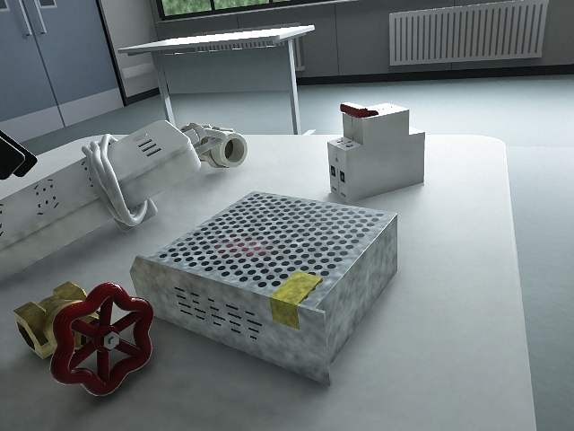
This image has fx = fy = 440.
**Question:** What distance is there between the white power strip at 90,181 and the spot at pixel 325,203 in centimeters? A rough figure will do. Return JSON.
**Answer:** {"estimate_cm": 18}

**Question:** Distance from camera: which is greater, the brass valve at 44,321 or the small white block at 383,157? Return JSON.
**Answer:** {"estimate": "small white block"}

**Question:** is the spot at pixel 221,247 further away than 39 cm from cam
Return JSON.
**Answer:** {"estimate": false}

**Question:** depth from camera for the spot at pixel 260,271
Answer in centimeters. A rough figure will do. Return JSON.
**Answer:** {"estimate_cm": 22}

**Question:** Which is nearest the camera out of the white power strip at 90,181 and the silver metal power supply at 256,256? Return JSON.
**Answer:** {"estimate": "silver metal power supply"}

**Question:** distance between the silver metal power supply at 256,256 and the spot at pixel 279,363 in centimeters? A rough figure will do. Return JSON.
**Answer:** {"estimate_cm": 5}

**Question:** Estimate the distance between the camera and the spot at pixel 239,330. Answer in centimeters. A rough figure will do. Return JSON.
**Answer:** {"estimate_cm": 22}

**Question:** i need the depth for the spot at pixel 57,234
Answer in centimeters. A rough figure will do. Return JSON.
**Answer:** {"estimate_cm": 31}

